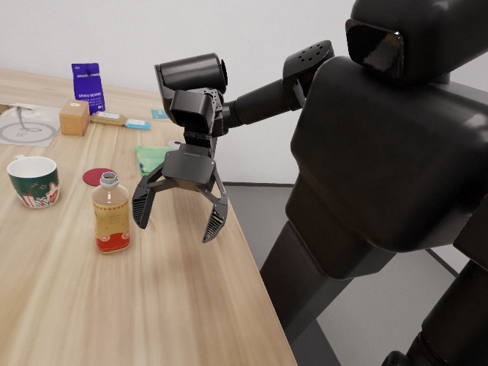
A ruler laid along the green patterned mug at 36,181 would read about 12 cm.
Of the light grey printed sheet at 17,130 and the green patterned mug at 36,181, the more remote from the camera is the light grey printed sheet.
